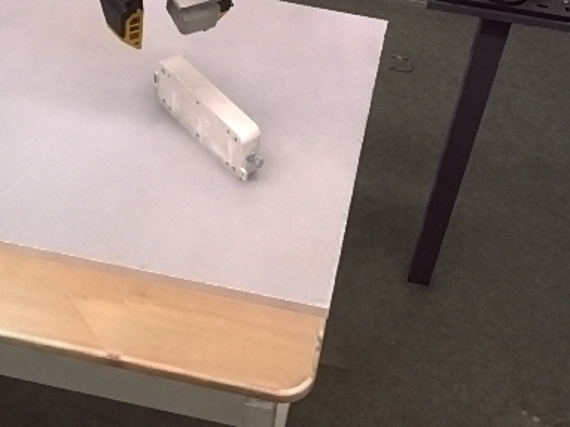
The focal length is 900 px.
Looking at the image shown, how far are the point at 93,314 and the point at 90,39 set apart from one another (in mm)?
426

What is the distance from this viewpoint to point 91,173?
1.02m

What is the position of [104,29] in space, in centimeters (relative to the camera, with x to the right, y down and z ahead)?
(-24.1, -24.7, 119.7)

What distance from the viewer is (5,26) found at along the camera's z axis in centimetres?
118.7

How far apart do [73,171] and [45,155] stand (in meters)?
0.04

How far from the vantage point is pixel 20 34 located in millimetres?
1177

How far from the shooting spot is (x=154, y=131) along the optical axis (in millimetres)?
1076

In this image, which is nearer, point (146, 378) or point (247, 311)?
point (247, 311)

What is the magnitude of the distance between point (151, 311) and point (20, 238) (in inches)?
6.49

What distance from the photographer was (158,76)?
1075 mm

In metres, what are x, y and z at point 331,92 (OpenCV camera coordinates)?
(0.059, -0.153, 1.144)

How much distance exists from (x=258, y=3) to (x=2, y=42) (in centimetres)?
35.1

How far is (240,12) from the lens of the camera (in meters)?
1.24

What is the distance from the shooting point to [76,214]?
0.98m

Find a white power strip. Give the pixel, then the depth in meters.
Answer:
[223, 142], 1.018 meters

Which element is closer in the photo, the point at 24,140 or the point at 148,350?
the point at 148,350

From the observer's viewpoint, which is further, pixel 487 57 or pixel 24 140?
pixel 487 57

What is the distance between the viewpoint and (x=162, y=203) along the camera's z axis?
3.291 feet
